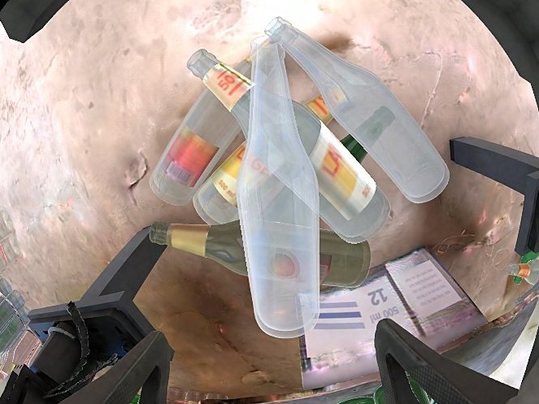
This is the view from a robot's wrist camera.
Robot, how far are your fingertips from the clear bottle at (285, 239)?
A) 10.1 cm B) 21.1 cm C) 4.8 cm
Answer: A
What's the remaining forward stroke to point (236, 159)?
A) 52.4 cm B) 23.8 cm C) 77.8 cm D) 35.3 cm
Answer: B
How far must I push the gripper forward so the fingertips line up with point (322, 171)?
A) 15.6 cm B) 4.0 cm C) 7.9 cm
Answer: A
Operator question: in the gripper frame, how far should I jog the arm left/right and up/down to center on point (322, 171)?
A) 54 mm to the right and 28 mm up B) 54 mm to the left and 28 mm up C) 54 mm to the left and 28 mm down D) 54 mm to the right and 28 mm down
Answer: A
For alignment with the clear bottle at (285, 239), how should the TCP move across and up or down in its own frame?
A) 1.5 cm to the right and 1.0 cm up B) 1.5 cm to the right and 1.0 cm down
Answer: B
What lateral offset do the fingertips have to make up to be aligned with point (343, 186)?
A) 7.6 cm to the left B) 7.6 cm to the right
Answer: B
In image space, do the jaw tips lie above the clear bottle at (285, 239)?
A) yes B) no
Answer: B
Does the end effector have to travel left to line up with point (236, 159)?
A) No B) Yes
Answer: B
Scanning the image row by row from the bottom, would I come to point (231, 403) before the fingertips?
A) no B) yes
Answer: B
